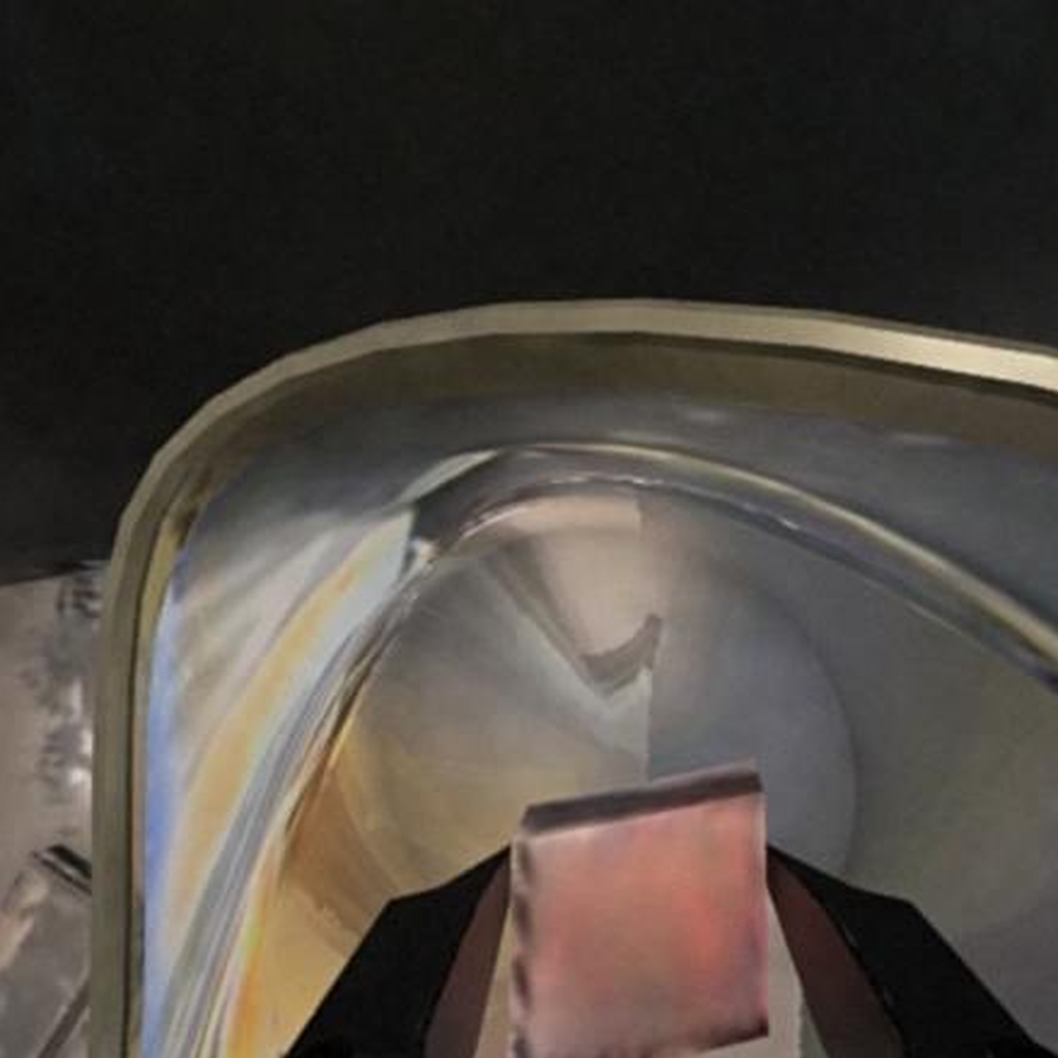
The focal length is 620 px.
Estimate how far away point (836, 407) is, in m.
0.064
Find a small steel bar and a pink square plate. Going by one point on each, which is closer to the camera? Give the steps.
Small steel bar: at (13, 1018), depth ≈ 23.8 cm
Pink square plate: at (684, 952), depth ≈ 10.5 cm
Depths: 10.5 < 23.8
Closer: pink square plate
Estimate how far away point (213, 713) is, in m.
0.081
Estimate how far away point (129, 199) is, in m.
0.119
